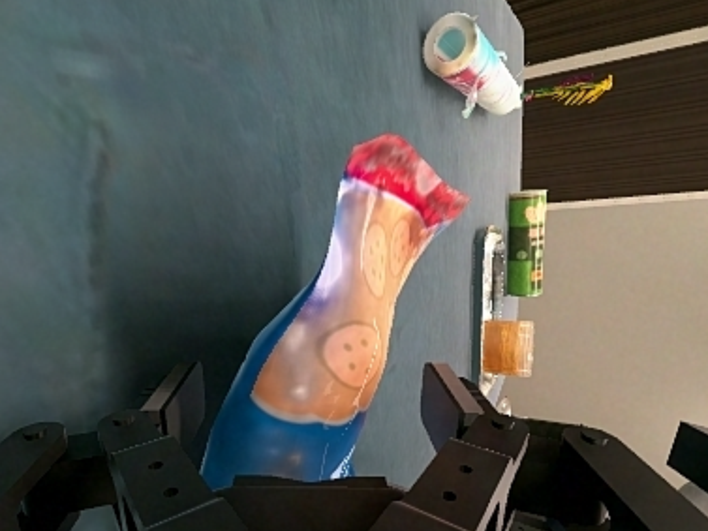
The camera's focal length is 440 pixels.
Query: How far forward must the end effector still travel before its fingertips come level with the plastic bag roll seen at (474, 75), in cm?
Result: 29.7
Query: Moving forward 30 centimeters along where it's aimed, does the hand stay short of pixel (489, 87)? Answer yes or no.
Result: yes
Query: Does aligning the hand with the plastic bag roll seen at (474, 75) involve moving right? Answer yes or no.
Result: yes
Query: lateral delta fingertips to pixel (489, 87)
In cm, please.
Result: right 17.6
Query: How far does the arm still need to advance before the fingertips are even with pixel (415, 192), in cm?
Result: 1.6
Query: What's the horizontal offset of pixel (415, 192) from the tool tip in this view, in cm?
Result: right 3.5
